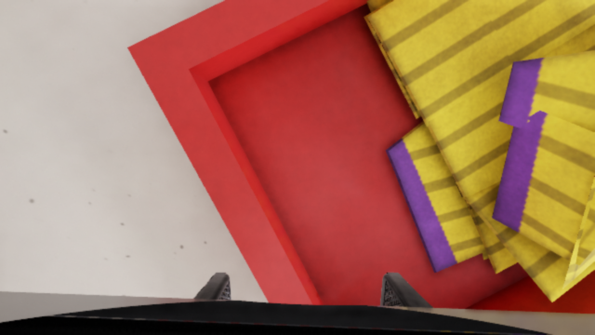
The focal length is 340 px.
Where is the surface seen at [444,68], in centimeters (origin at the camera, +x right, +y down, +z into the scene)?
(9.8, -6.6, 22.3)

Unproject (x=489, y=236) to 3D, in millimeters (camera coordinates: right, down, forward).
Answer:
(145, 52, 253)

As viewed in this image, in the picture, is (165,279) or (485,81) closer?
(485,81)

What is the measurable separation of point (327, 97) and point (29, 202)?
21.9 centimetres

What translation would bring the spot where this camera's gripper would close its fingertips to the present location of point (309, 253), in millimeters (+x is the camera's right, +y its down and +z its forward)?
(5, 16, 120)

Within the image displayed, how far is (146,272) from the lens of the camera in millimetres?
246

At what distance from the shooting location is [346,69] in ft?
0.769

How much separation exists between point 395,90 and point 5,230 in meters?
0.290

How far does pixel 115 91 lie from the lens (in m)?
0.226

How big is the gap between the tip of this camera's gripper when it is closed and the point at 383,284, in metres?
0.030

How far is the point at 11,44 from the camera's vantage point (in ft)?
0.710

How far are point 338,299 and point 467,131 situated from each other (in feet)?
0.508

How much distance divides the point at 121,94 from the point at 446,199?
0.243m

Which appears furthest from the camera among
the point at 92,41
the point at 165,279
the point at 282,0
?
the point at 165,279

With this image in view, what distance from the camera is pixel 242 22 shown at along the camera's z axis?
170 millimetres

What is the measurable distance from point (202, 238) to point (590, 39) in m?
0.310

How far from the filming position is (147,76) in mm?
169

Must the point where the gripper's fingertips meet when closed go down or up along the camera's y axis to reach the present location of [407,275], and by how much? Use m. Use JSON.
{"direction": "down", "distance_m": 0.036}

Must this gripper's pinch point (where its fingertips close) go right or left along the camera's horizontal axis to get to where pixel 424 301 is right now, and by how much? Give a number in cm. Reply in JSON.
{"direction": "right", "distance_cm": 3.7}

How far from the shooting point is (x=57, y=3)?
0.707 feet

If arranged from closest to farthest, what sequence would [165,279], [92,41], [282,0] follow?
1. [282,0]
2. [92,41]
3. [165,279]

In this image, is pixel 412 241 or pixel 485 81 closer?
pixel 485 81

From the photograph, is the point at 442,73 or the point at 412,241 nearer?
the point at 442,73

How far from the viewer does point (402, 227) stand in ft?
0.838

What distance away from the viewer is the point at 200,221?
244mm

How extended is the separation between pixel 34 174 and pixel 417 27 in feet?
0.903

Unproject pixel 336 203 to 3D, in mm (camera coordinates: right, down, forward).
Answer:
(29, 26, 248)
